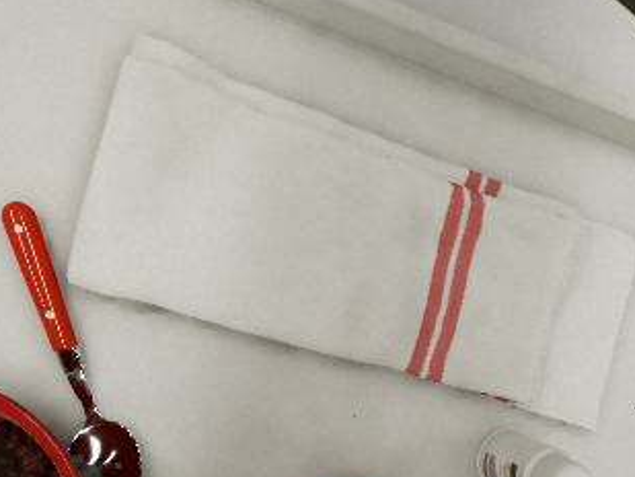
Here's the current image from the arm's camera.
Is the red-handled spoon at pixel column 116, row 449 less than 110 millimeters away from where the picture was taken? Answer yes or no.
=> no
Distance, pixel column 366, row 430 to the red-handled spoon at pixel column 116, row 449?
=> 158 millimeters
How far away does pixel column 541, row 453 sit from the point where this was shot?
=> 243 millimeters
